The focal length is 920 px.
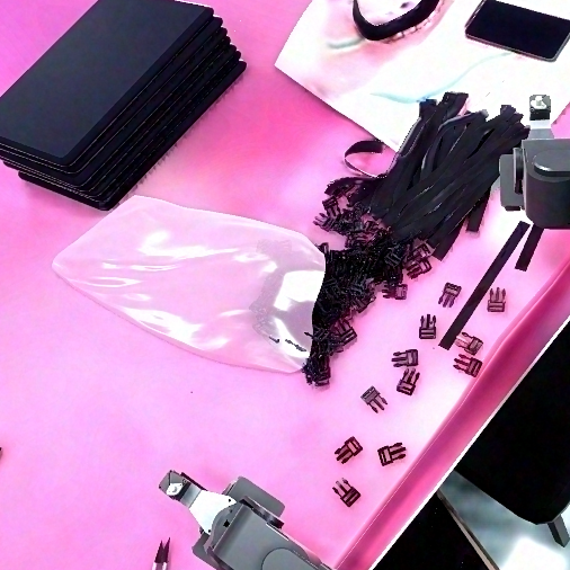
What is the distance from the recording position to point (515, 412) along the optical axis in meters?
1.423

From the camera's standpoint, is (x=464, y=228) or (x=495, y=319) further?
(x=464, y=228)

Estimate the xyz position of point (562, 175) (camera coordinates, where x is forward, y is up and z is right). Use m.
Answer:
(0.959, 0.116, 0.293)

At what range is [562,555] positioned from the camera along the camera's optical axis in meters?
1.733

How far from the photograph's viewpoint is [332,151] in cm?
144.4

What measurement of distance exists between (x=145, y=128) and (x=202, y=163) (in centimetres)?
10.8

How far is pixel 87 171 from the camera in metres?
1.460

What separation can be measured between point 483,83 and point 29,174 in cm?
77.2

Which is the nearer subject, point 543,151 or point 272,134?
point 543,151

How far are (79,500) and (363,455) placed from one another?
411 mm

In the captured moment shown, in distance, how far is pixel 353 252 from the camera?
1.317m

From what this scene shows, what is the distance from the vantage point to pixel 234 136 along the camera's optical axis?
5.029ft

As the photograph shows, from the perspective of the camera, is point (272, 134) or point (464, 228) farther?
point (272, 134)

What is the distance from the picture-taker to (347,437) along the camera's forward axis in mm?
1206

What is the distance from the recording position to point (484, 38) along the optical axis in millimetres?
1421

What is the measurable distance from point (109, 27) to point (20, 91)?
0.600ft

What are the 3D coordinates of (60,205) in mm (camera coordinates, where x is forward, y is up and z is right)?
(1599, 138, -388)

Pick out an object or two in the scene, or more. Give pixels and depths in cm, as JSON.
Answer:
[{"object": "clear plastic bag", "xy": [222, 303], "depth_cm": 132.7}, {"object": "white sheet", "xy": [528, 76], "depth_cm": 137.6}]
